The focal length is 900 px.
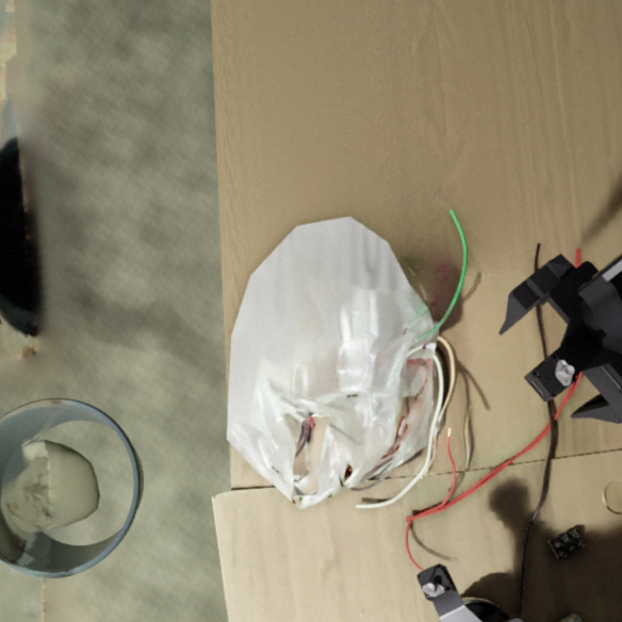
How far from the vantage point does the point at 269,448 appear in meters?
0.937

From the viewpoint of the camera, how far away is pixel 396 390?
3.142 feet

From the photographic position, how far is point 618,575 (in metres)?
0.958

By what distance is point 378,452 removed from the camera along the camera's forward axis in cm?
94.7

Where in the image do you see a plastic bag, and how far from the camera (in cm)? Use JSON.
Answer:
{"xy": [324, 294], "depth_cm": 95.7}

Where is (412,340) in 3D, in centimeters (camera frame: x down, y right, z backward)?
(3.1, 10.8, -96.0)

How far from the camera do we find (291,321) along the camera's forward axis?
95.9 cm

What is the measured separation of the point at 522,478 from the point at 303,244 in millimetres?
347

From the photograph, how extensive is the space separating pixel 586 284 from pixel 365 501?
37.9 centimetres

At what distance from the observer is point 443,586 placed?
79.8 centimetres

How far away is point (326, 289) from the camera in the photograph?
95.9cm

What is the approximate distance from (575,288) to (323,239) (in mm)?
325

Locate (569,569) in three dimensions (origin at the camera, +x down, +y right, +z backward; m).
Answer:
(0.274, 0.274, -0.959)

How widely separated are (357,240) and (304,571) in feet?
1.179

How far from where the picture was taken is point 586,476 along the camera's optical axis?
0.972 meters

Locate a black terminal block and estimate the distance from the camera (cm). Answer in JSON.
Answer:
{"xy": [567, 540], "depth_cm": 95.1}
